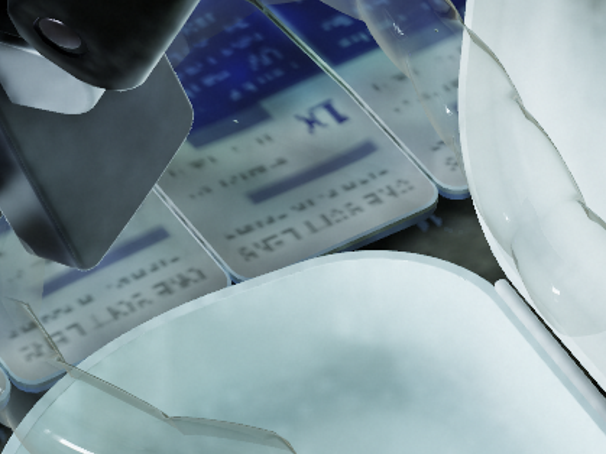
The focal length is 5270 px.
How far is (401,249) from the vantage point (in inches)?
24.10

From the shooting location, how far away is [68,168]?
51.5cm

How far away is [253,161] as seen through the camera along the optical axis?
0.616 meters

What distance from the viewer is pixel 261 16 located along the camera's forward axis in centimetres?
63.1

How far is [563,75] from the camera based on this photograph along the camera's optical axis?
0.567m

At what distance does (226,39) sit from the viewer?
628 millimetres

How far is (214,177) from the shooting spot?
2.012ft

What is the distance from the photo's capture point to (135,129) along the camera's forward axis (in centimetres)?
52.3

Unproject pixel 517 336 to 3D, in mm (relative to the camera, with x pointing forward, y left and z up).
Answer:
(570, -23, -12)

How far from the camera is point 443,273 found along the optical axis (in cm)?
57.9
